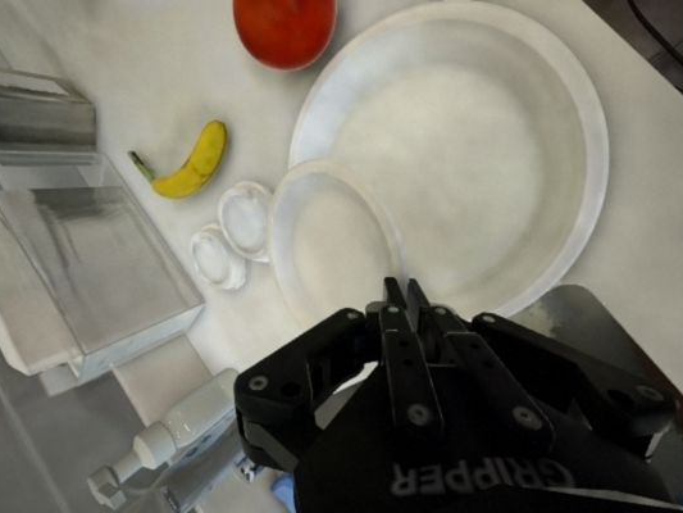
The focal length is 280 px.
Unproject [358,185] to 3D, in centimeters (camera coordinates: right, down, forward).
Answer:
(1.0, -4.2, 16.5)

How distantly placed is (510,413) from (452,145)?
17.6 cm

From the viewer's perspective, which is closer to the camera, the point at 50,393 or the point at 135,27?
the point at 135,27

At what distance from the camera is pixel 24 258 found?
327mm

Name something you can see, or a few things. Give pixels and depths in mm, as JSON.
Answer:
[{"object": "clear rectangular container", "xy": [98, 303], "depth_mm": 340}, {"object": "pale grey bottle", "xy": [201, 402], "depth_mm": 374}, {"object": "yellow banana", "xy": [186, 184], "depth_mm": 330}]

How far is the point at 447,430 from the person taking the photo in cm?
7.0

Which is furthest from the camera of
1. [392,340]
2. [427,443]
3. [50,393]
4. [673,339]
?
[50,393]

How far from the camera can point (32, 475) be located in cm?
32.3

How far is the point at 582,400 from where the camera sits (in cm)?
8.4

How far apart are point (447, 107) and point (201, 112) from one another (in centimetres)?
27.3

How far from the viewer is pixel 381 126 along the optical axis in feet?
0.71

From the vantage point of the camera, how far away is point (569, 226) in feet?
0.52

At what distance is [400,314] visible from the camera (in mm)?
118

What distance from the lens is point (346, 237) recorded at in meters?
0.20

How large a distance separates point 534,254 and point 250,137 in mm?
276

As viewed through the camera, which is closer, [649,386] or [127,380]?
[649,386]

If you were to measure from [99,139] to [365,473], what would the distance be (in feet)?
2.02

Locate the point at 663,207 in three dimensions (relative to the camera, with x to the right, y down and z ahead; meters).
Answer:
(0.176, -0.027, 0.150)
